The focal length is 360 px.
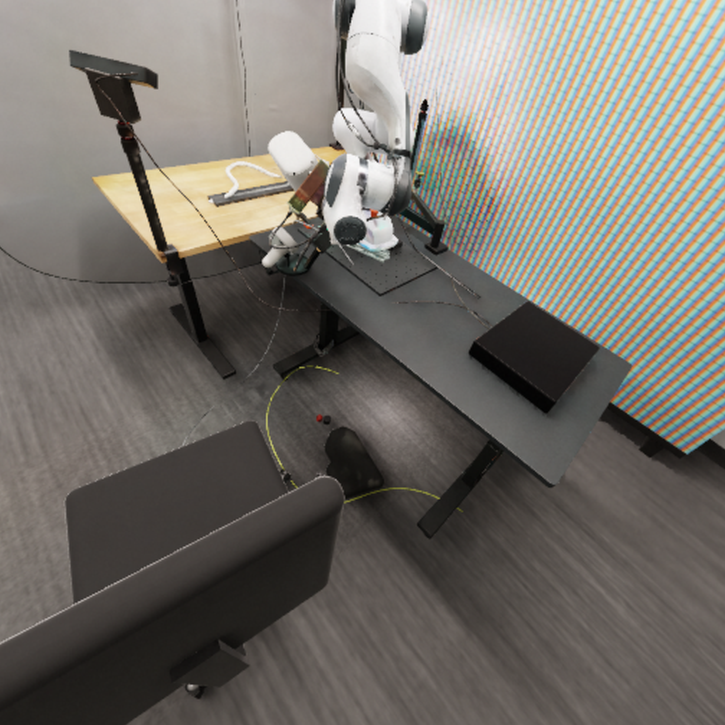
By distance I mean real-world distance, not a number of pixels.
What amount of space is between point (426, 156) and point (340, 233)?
1486 mm

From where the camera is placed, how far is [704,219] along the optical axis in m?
1.173

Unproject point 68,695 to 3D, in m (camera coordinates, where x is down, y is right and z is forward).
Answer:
(0.310, -0.271, 0.400)

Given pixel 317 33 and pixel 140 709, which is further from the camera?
pixel 317 33

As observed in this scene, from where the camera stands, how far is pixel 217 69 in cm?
156.8

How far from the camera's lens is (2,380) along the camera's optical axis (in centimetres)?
170.7

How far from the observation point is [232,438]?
109.1cm

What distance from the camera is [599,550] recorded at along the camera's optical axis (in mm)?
1444

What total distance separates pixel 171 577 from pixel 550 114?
6.148 feet

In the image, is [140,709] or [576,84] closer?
[140,709]

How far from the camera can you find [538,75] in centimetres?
134.8

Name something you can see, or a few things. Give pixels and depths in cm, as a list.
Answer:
- office chair (74, 681): 38.0 cm
- flat black box (528, 366): 96.5 cm
- black channel bar (255, 193): 149.8 cm

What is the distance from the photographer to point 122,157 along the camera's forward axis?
1.617 meters

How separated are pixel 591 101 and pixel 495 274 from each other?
0.848 m

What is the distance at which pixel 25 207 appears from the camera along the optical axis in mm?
1569

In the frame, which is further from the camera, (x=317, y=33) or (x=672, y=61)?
(x=317, y=33)

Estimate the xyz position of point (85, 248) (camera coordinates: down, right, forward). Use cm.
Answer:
(-54.4, -125.8, 179.2)

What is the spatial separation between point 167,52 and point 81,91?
1.158 ft
